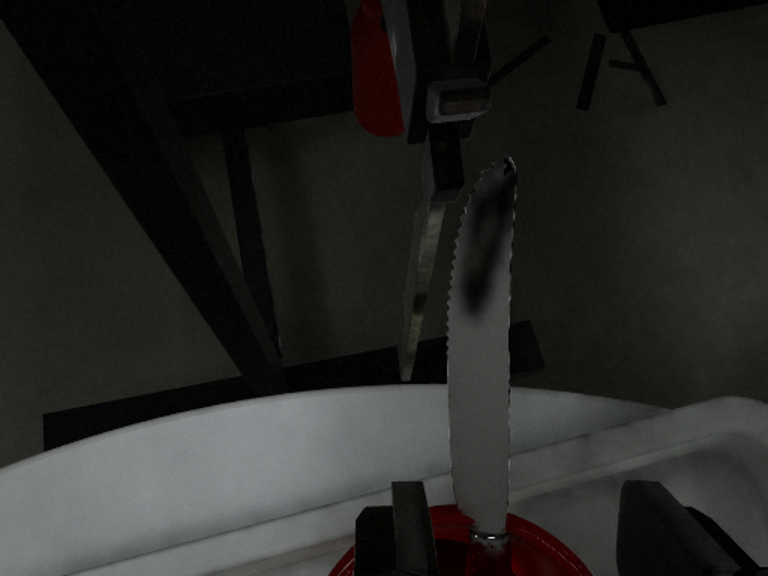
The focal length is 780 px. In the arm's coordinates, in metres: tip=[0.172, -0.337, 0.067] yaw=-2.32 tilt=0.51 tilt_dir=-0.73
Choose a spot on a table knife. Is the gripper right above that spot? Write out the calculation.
Table knife: pixel (494, 225)
Spot straight below the gripper: (476, 534)
Error right in the picture ≈ -0.001 m
Error up in the picture ≈ 0.067 m
Picture right, in the arm's axes = (cos(yaw), sin(yaw)) = (cos(-2.32), sin(-2.32)) = (-0.681, -0.732)
Picture up, in the arm's axes = (-sin(yaw), cos(yaw)) = (0.732, -0.681)
Move = error right · picture right + error up · picture up = -0.001 · (-0.681, -0.732) + 0.067 · (0.732, -0.681) = (0.050, -0.045) m
Target = tip + move = (0.172, -0.337) + (0.050, -0.045) = (0.222, -0.382) m
Length of the move = √(0.050² + (-0.045)²) = 0.067 m
Lined up (within 0.02 m)? 0.067 ≥ 0.02, so no
